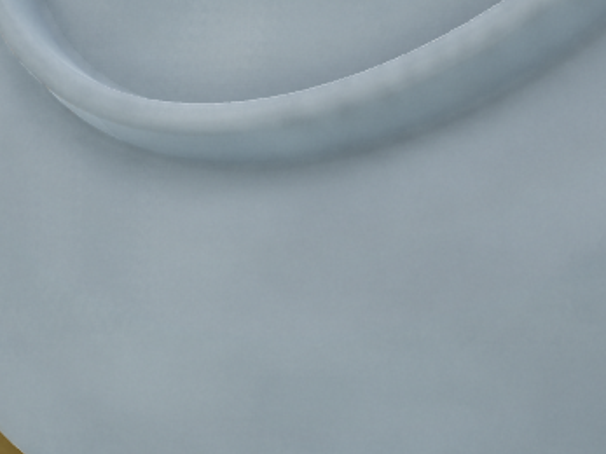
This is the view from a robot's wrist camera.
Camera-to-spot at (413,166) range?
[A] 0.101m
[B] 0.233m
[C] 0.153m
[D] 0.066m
[A]
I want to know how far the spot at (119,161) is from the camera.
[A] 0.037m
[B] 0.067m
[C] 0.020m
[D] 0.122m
[D]
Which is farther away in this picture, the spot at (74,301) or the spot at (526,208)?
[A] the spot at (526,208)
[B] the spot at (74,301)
[B]
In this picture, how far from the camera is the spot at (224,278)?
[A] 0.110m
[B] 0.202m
[A]
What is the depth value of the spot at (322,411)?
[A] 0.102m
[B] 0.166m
[A]
